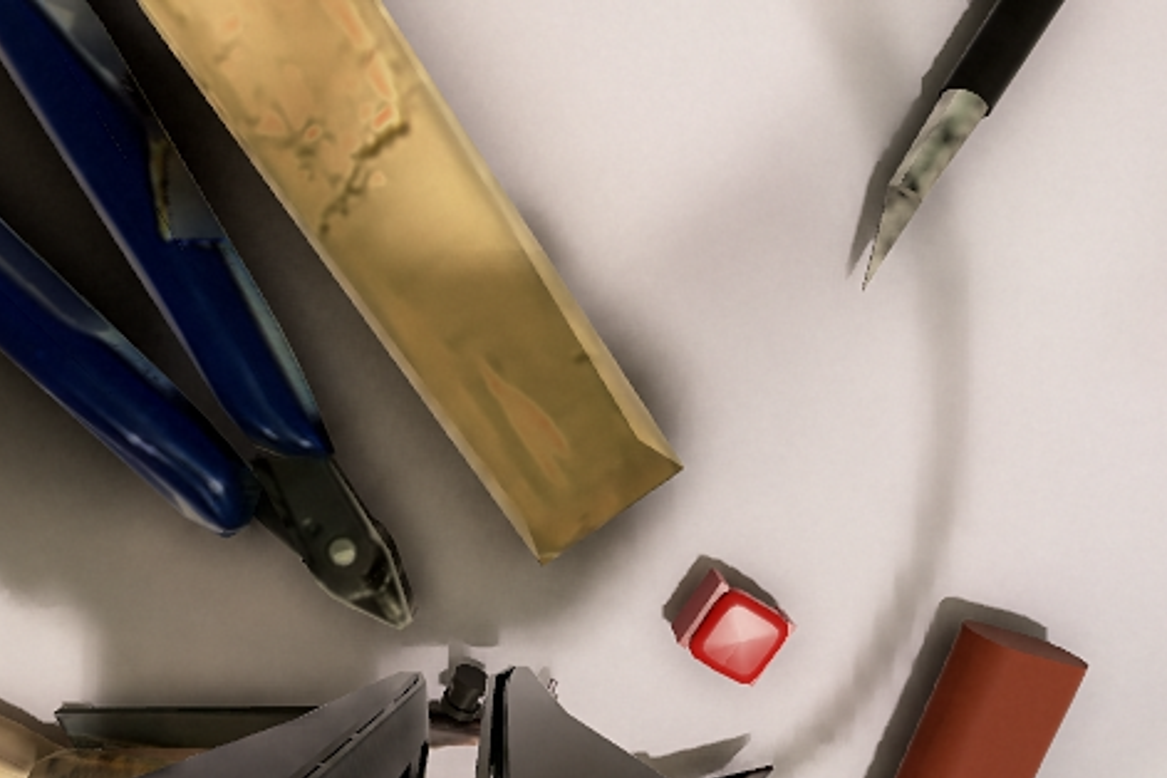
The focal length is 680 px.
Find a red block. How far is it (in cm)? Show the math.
Position in the image: (734, 618)
Endpoints: (707, 666), (753, 597)
Apparent span = √((753 − 707)² + (666 − 597)²) = 83 px
True span ≈ 1.5 cm
Distance from the camera = focal length × true span ÷ apparent span = 680 × 1.5 ÷ 83 = 12.3 cm
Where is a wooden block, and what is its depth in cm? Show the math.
Position in the image: (581, 422)
Endpoints: (342, 285), (493, 176)
Apparent span = √((493 − 342)² + (285 − 176)²) = 186 px
True span ≈ 2.5 cm
Distance from the camera = focal length × true span ÷ apparent span = 680 × 2.5 ÷ 186 = 9.1 cm
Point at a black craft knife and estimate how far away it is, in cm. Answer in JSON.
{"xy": [957, 120], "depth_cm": 10.5}
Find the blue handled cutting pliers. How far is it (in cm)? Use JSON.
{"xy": [325, 506], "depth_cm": 12.0}
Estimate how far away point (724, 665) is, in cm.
12.2
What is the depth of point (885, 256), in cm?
11.2
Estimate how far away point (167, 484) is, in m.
0.12
